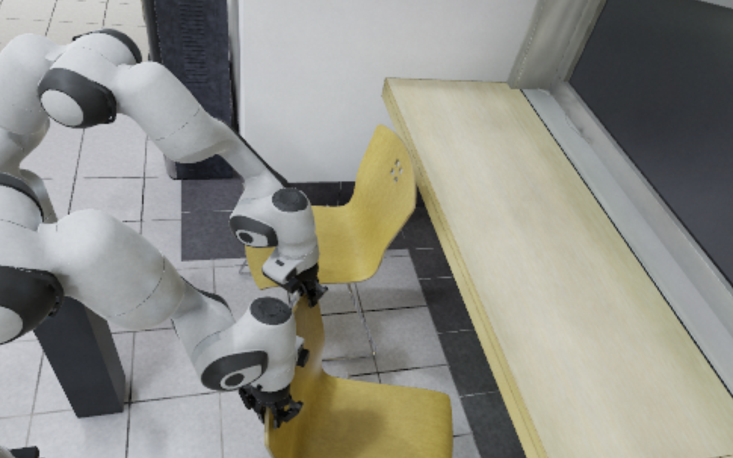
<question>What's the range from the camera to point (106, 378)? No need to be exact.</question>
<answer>Roughly 6 feet.</answer>
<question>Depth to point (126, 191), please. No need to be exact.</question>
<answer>Roughly 9 feet.</answer>
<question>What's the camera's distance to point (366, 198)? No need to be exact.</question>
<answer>Roughly 7 feet.</answer>
